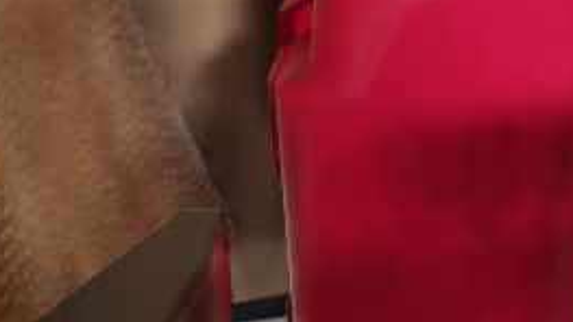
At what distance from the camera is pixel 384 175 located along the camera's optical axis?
0.396 ft

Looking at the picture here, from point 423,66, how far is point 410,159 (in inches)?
0.40

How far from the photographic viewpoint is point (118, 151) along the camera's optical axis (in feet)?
0.454

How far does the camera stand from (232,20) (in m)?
0.145

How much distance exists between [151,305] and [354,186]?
39 mm

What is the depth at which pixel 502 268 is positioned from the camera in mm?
124

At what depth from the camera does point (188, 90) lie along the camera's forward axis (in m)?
0.152

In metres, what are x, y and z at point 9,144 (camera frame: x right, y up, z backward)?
(-0.026, 0.002, -0.120)

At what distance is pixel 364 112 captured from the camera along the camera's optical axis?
0.117 meters

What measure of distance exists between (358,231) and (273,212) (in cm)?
3.6

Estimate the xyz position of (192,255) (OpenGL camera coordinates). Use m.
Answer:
(-0.007, -0.007, -0.096)

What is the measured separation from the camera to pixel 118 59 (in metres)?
0.141

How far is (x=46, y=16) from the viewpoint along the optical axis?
0.422 ft

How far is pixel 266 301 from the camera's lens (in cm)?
17.4

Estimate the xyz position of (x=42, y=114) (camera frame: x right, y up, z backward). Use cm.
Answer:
(-2.4, 0.5, -12.6)
